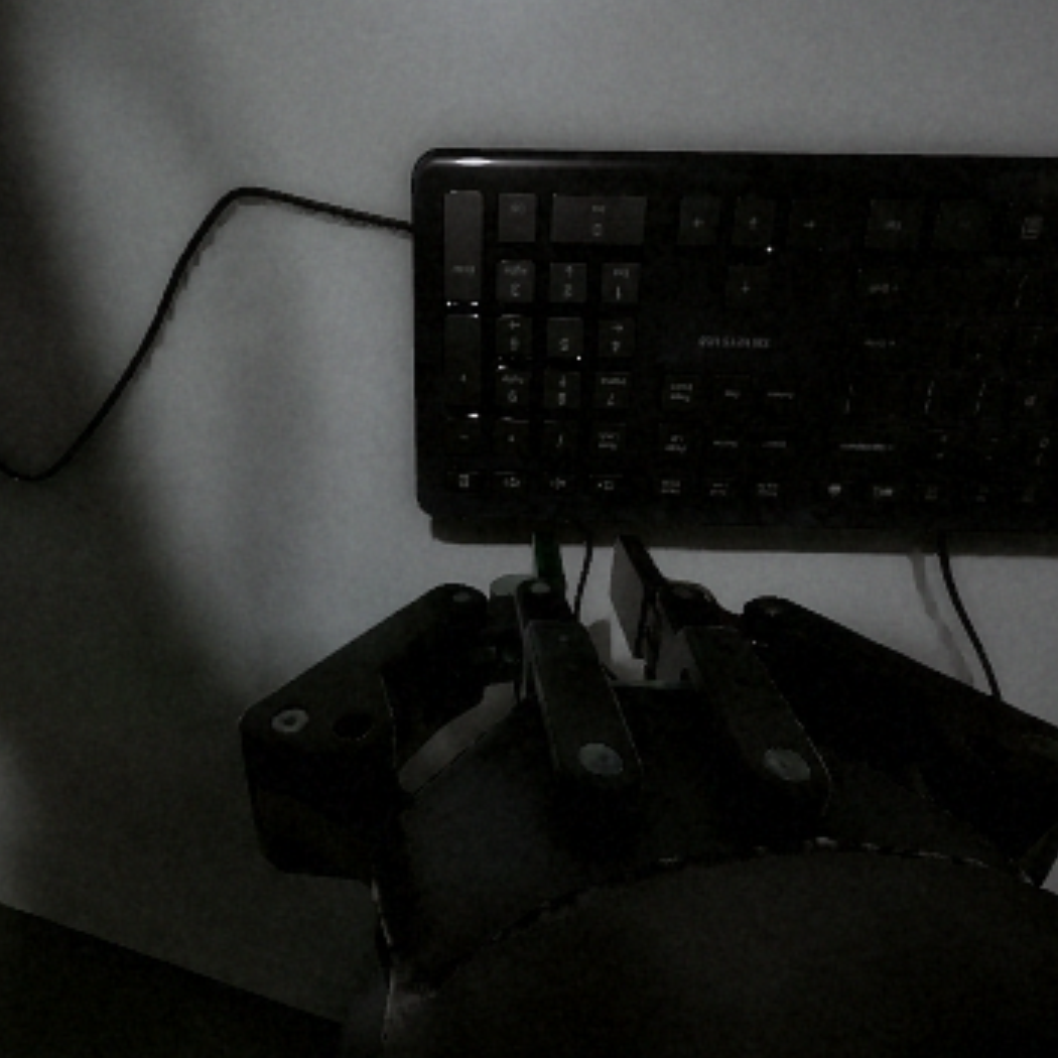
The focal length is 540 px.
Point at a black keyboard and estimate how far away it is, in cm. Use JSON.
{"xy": [1023, 312], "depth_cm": 20.0}
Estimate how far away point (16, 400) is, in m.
0.243
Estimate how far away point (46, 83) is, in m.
0.201
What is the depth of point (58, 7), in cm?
19.3
